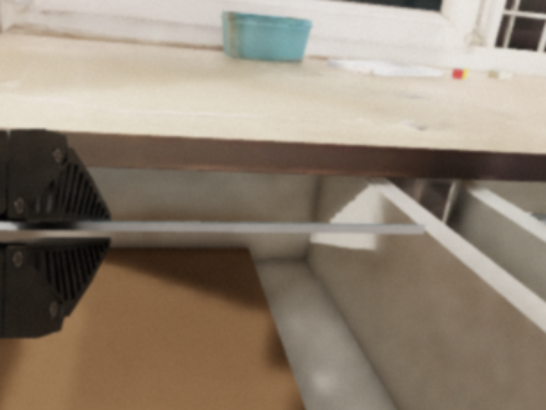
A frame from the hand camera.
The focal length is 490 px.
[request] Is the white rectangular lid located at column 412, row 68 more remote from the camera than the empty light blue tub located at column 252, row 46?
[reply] Yes
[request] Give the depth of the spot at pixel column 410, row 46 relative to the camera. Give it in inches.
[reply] 36.0 in
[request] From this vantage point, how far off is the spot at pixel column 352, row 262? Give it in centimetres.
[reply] 38.2 cm
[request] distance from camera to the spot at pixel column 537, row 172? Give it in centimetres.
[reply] 36.9 cm
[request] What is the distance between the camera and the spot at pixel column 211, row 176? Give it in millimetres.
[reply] 429 mm
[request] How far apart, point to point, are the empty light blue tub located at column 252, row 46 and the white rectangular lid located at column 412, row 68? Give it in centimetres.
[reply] 30.4 cm
